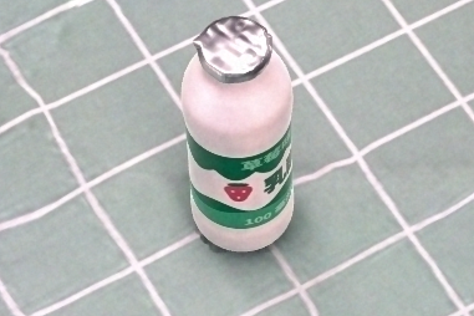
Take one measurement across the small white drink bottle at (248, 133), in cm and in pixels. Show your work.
Real span ≈ 3.6 cm
Endpoints: (185, 133), (291, 133)
Span in the image = 291 - 185 = 106 px
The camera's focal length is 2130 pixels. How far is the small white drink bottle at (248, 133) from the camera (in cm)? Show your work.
Depth = focal length * real span / span in the image = 2130 * 3.6 / 106 = 72.3 cm
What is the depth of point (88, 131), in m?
0.809
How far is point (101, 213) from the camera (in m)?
0.791
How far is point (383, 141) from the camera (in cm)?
81.1
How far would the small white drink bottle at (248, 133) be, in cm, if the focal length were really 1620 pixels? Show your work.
Depth = focal length * real span / span in the image = 1620 * 3.6 / 106 = 55.0 cm
